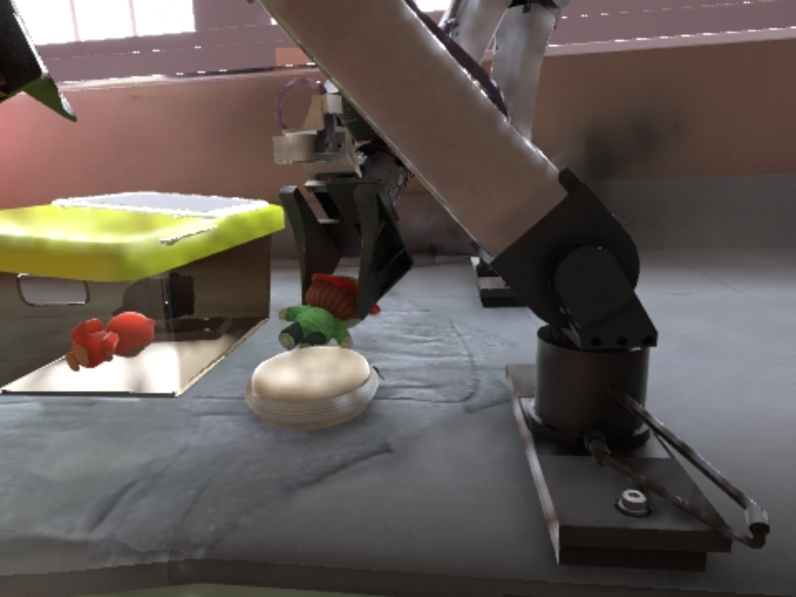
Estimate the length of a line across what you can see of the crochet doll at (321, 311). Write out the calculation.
True size ~ 7.4 cm
Edge pixels: (279, 311), (356, 311)
Size in the image = 356 - 279 = 77 px
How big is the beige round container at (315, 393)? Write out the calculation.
True size ~ 10.4 cm
Edge pixels: (247, 402), (379, 373)
Size in the image = sqrt((379 - 247)**2 + (402 - 373)**2) = 135 px
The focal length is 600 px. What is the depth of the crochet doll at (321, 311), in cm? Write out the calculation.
Depth = focal length * true size / size in the image = 600 * 7.4 / 77 = 57.7 cm
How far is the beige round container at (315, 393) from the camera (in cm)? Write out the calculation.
Depth = focal length * true size / size in the image = 600 * 10.4 / 135 = 46.2 cm
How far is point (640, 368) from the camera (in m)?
0.33
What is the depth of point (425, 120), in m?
0.30
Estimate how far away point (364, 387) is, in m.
0.44
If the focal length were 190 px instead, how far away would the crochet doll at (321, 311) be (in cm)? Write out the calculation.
Depth = focal length * true size / size in the image = 190 * 7.4 / 77 = 18.3 cm
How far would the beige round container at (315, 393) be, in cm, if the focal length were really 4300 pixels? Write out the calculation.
Depth = focal length * true size / size in the image = 4300 * 10.4 / 135 = 331.3 cm
